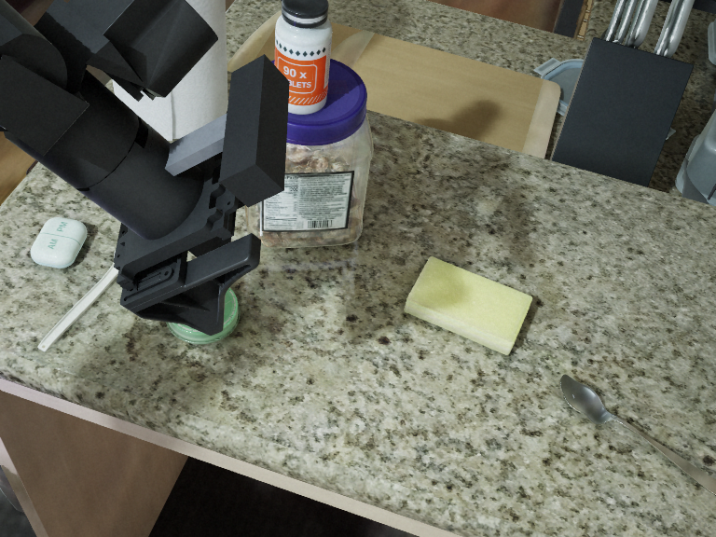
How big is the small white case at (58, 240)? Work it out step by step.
Real size ≈ 5.7 cm
Edge pixels: (46, 266), (70, 219)
Size in the image = √((70 − 46)² + (266 − 219)²) = 53 px
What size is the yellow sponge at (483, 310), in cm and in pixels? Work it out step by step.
Real size ≈ 11.5 cm
Edge pixels: (415, 282), (520, 326)
Size in the image = √((520 − 415)² + (326 − 282)²) = 114 px
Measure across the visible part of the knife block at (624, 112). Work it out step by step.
Real size ≈ 12.9 cm
Edge pixels: (571, 95), (670, 128)
Size in the image = √((670 − 571)² + (128 − 95)²) = 104 px
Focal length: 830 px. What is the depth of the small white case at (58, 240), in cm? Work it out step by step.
Distance = focal length × real size ÷ size in the image = 830 × 5.7 ÷ 53 = 89.3 cm
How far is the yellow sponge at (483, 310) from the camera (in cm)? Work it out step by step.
Distance = focal length × real size ÷ size in the image = 830 × 11.5 ÷ 114 = 83.7 cm
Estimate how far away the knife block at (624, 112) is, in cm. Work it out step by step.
Distance = focal length × real size ÷ size in the image = 830 × 12.9 ÷ 104 = 103.0 cm
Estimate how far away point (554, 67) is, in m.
1.337
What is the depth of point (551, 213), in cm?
97.2
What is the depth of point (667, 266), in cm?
93.5
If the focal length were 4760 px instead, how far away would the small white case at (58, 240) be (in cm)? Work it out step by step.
Distance = focal length × real size ÷ size in the image = 4760 × 5.7 ÷ 53 = 511.9 cm
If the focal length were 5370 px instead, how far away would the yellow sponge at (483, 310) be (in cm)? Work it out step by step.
Distance = focal length × real size ÷ size in the image = 5370 × 11.5 ÷ 114 = 541.7 cm
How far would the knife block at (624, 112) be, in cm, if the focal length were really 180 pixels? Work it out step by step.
Distance = focal length × real size ÷ size in the image = 180 × 12.9 ÷ 104 = 22.3 cm
